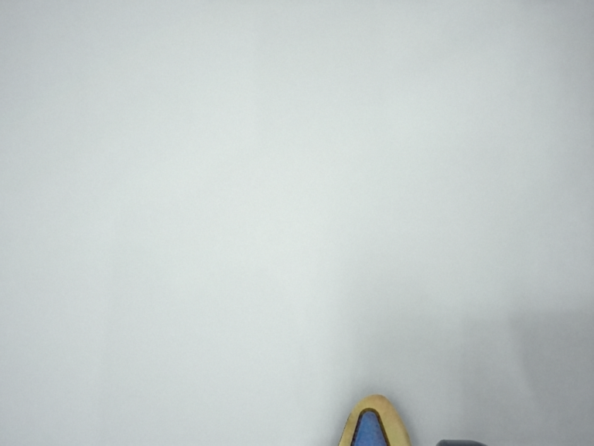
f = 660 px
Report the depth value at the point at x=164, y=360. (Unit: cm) 10.7 cm
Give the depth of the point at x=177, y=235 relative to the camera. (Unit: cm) 11.5 cm
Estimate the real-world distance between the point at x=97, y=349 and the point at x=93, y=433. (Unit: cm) 1.3 cm
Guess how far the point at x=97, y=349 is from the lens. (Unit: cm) 10.8 cm
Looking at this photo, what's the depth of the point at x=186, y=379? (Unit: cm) 10.6 cm
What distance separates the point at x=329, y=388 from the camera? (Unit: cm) 10.5 cm
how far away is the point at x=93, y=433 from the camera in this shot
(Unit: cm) 10.3 cm
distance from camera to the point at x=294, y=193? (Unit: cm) 11.8 cm
